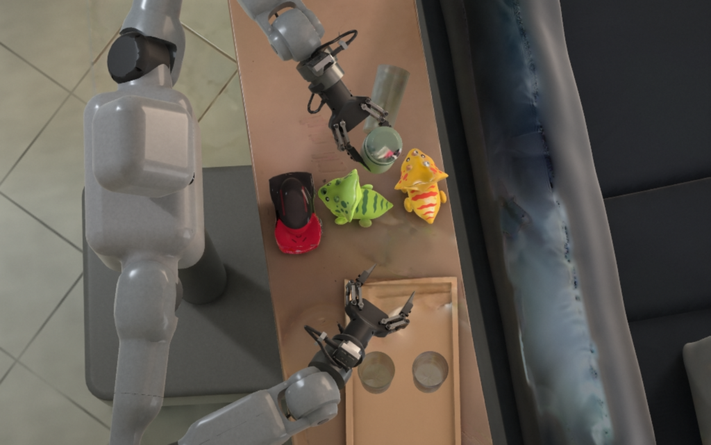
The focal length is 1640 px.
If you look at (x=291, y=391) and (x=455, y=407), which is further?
(x=455, y=407)

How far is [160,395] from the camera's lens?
2.907 m

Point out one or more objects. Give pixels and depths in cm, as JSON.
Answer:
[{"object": "green toy dinosaur", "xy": [342, 197], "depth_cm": 325.0}, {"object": "drinking glass", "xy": [429, 363], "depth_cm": 327.6}, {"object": "yellow toy dinosaur", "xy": [413, 166], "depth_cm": 326.9}]

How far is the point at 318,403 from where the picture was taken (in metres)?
2.855

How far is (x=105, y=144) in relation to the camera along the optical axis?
261.3 cm

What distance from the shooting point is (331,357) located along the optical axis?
114.61 inches

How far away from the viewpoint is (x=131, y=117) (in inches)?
102.21

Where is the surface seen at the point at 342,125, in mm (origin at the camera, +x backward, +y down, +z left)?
(-3072, -181, 24)

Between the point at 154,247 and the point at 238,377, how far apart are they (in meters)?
1.109

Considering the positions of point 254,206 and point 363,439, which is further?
point 254,206

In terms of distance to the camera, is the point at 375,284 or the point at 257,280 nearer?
the point at 375,284

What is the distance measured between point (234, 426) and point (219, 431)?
0.028 m

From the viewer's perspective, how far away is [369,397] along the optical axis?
3.277 m

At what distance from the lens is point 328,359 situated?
9.504ft

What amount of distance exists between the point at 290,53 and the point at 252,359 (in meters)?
1.170

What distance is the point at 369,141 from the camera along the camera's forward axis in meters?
2.978

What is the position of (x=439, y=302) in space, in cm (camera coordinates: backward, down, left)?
(-331.6, 16.0, -16.9)

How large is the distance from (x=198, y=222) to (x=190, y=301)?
3.283 feet
